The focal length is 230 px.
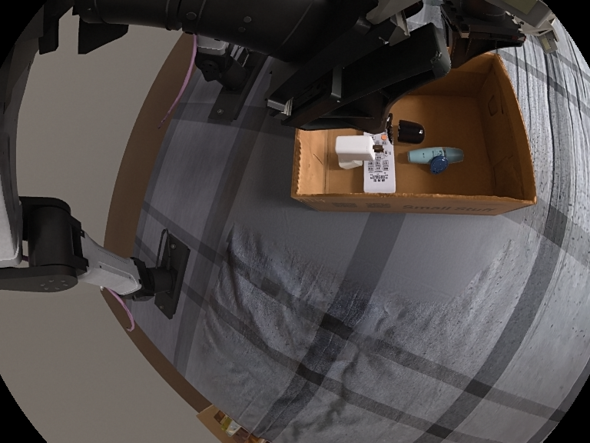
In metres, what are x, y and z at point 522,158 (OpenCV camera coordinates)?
(0.274, -0.076, 0.170)

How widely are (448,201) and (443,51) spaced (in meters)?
0.20

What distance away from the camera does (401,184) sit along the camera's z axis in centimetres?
32.2

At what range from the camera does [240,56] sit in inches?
17.67

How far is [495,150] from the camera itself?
23.9cm

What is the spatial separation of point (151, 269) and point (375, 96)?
1.715ft

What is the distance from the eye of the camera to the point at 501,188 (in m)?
0.23

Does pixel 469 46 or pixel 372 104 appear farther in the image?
pixel 469 46

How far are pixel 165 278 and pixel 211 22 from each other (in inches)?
20.32

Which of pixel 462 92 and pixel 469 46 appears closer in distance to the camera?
pixel 469 46

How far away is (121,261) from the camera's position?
1.000ft

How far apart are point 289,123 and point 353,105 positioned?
0.138 feet

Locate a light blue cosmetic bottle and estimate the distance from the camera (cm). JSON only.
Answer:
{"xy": [423, 154], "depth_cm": 28.8}

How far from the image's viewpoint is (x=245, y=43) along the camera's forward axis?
0.253 feet

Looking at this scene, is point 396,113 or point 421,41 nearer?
point 421,41

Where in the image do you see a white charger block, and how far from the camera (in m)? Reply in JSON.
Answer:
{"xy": [352, 150], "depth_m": 0.283}

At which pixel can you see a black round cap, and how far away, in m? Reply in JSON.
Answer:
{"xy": [415, 132], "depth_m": 0.285}

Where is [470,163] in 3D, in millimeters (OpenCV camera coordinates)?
(273, -90, 275)

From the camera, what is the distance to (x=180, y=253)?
470 mm

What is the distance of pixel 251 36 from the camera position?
7.1cm
